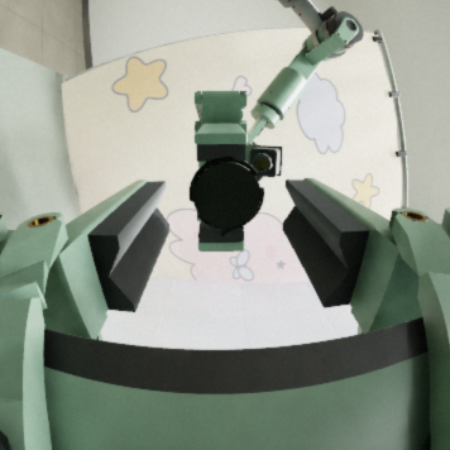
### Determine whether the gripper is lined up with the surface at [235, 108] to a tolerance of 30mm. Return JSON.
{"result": false}

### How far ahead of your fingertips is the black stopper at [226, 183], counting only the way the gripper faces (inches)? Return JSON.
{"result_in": 0.4}

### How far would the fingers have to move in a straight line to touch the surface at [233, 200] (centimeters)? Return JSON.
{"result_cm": 1.1}

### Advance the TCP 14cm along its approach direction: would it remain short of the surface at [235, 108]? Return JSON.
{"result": false}

